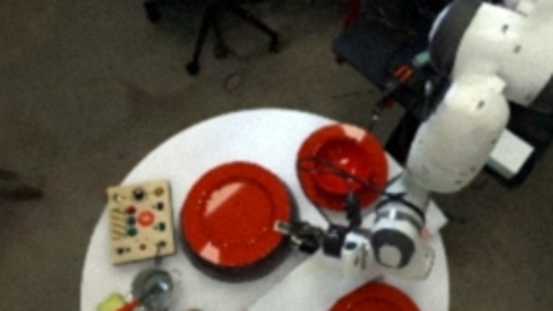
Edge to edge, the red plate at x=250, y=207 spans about 25.2 centimeters.
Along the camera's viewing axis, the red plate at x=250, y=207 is 102.7 centimeters out.
